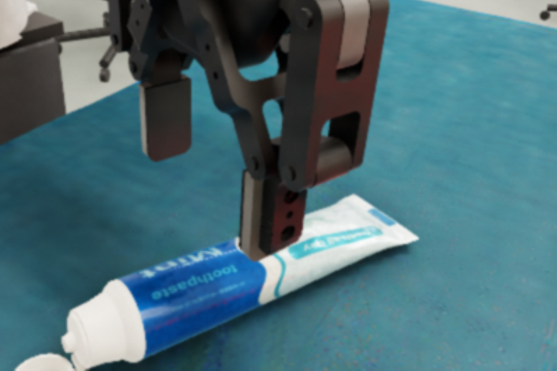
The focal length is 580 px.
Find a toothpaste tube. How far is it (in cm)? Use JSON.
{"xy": [207, 299], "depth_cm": 25.2}
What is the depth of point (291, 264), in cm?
27.9
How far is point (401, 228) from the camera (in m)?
0.333
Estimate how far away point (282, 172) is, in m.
0.172
